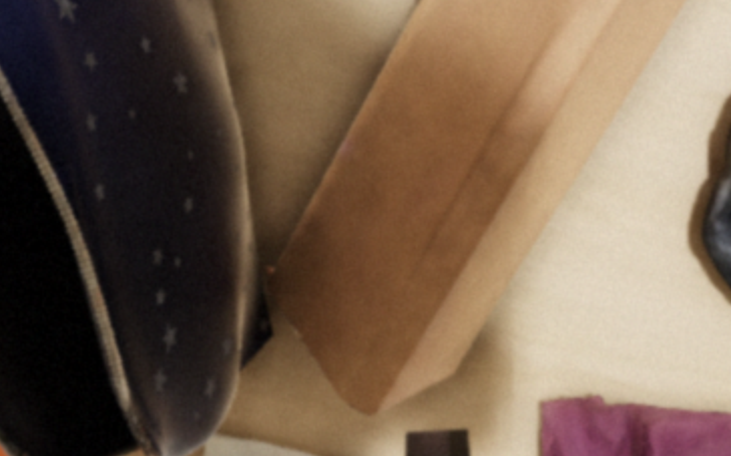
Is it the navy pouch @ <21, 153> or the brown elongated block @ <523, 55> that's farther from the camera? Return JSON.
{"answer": "navy pouch"}
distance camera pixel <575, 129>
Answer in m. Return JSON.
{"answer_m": 0.409}
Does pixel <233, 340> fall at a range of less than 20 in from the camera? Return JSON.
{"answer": true}
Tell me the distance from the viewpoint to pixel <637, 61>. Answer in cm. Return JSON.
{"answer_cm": 41.8}
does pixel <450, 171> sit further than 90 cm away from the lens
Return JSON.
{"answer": false}
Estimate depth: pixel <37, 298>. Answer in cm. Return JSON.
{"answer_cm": 44.5}
